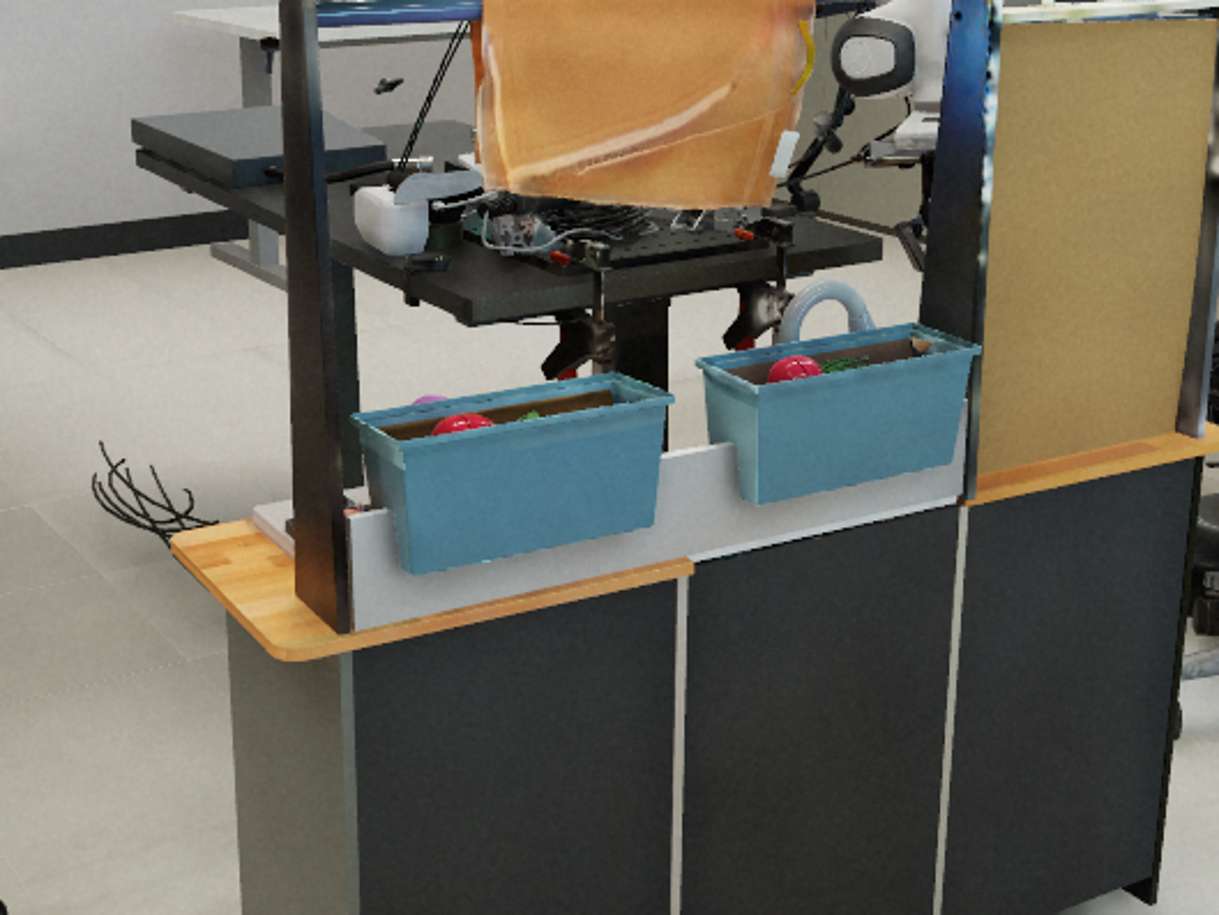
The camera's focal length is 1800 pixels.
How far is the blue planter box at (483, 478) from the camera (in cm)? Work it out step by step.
Actual span ≈ 25.4 cm
Endpoints: (369, 497), (661, 450)
Span in the image = √((661 − 369)² + (497 − 450)²) = 296 px
Distance from the camera = focal length × actual span / span in the image = 1800 × 25.4 / 296 = 154.5 cm
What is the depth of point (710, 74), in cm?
153.9
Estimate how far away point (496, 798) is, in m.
1.600
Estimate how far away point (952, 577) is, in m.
1.817
